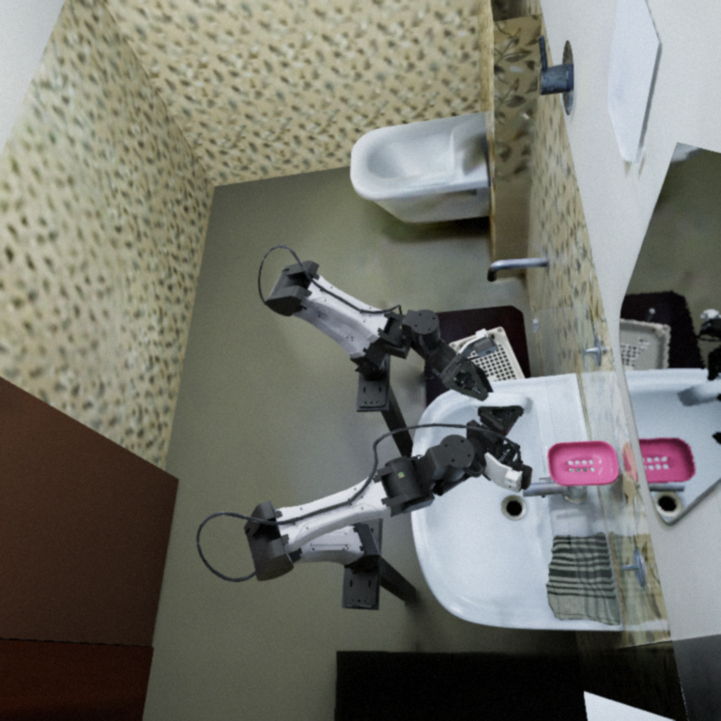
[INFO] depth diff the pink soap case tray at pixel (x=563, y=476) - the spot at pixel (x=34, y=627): -1.7 feet
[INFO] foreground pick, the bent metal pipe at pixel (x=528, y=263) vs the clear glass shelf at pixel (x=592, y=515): The clear glass shelf
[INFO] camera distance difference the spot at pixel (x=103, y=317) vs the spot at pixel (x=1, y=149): 1.3 feet
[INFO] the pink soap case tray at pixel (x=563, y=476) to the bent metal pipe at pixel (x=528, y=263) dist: 2.9 feet
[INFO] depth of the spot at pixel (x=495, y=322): 6.0 feet
